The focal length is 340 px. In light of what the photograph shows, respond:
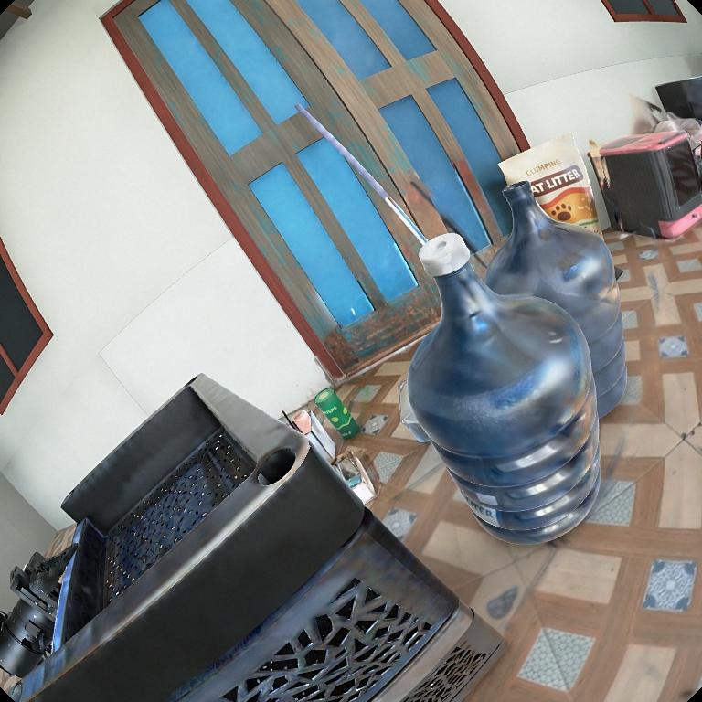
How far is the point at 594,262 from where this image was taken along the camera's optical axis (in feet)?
1.416

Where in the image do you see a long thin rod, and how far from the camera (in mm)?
(398, 214), 958 mm

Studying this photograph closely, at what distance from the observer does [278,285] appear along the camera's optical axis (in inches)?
48.07

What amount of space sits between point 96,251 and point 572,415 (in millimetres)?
1609

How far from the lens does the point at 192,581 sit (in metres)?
0.107

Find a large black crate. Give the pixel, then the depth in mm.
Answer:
(408, 686), 193 mm

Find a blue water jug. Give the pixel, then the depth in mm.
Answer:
(528,452), 340 mm

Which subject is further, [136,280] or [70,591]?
[136,280]

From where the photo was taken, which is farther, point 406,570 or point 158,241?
point 158,241

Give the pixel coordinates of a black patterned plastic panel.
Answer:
(421, 594)

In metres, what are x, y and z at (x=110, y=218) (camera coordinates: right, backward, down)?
(-0.978, -1.042, -0.536)

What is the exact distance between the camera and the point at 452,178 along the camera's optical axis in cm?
111.0

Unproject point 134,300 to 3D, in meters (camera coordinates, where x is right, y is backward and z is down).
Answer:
(-0.899, -1.184, -0.211)

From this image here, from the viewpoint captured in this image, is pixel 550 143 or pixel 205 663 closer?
pixel 205 663

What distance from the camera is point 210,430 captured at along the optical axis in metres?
0.423

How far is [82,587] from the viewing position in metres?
0.198

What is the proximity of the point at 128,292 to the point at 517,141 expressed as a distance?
5.565ft

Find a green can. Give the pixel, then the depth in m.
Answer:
(344, 427), 1.016 m

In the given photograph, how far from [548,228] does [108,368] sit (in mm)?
1719

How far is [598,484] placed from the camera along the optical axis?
1.392 feet

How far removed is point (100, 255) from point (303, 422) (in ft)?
3.628

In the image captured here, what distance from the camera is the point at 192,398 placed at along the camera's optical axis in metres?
0.409
